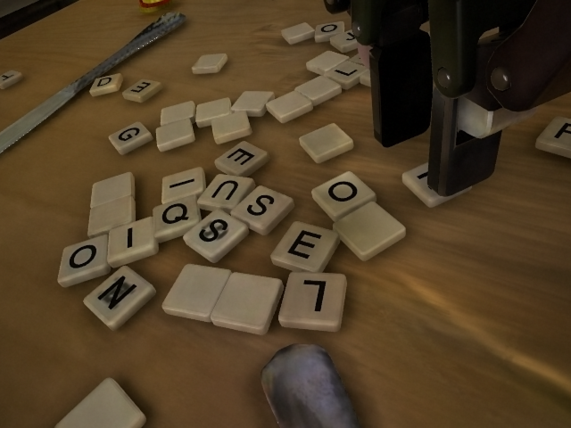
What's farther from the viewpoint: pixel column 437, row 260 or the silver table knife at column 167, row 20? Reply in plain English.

The silver table knife at column 167, row 20, by depth.

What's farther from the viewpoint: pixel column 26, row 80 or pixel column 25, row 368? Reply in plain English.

Pixel column 26, row 80, by depth.

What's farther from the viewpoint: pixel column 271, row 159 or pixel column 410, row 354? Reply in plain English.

Pixel column 271, row 159, by depth.

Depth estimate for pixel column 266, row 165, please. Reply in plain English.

I'd say 191 mm.

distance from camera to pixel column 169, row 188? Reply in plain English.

The depth is 185 mm.

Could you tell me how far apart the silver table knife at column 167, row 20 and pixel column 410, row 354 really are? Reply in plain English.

roughly 327 mm

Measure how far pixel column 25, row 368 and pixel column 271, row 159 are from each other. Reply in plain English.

122 mm

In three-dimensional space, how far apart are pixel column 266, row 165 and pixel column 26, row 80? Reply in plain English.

Estimated: 253 mm.

